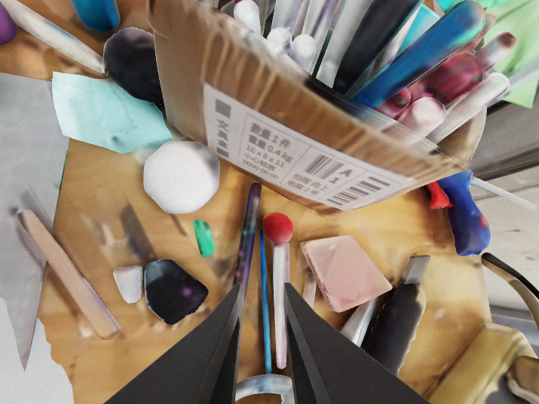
Between the cardboard pen box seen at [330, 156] and the gray cutting mat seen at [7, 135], the end effector is closest to the cardboard pen box.
Between the wooden stick seen at [65, 270] and the dark purple pen seen at [240, 262], the end effector is closest to the dark purple pen.
Between the surface at [268, 356] and the surface at [512, 31], the end effector is closest to the surface at [268, 356].
To bring the jaws onto the surface at [50, 24] vertically in the wrist view, the gripper should travel 0.143 m up.
Along the tool axis, the surface at [50, 24] sits beyond the tool tip by 0.121 m.
With respect to the fingers, the surface at [50, 24] is located on the left.
